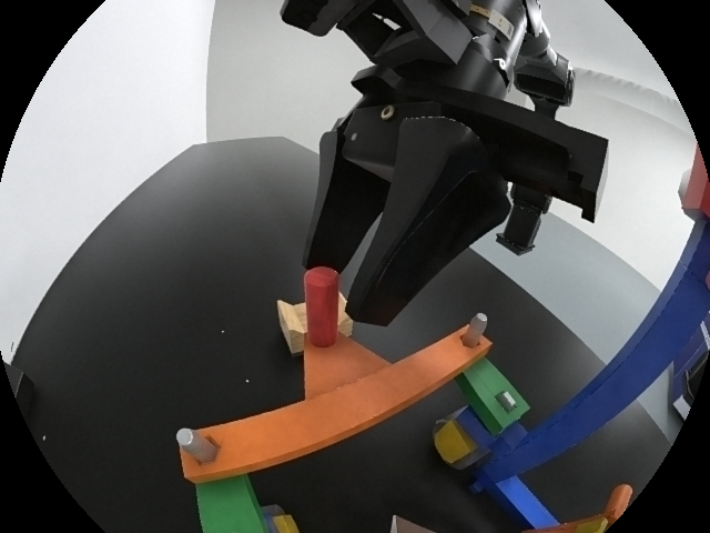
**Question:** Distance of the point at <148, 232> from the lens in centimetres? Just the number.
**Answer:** 35.3

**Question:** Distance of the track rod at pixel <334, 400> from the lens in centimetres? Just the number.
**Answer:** 9.4

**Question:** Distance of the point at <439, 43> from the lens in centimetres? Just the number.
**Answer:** 6.2

